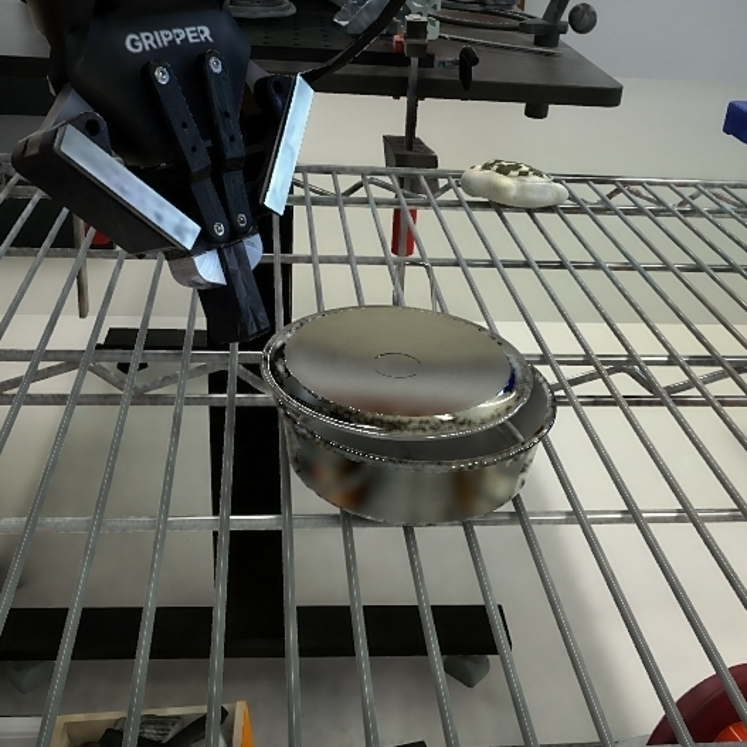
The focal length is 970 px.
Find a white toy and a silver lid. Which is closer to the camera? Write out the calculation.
White toy: at (491, 184), depth ≈ 59.8 cm
Silver lid: at (366, 359), depth ≈ 35.4 cm
Depths: 35.4 < 59.8
Closer to the camera: silver lid
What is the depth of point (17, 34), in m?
0.817
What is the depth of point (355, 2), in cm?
88.1
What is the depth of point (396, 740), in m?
1.119
